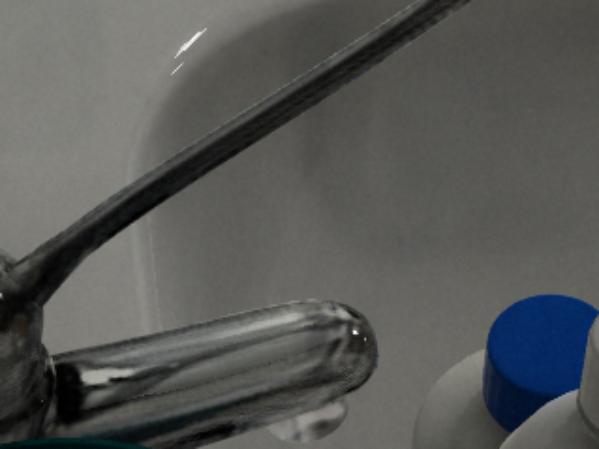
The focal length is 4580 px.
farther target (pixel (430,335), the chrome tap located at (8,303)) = pixel (430,335)
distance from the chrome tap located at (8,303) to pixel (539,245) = 0.32m
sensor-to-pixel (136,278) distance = 1.24m
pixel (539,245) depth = 1.37m
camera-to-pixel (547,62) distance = 1.36m
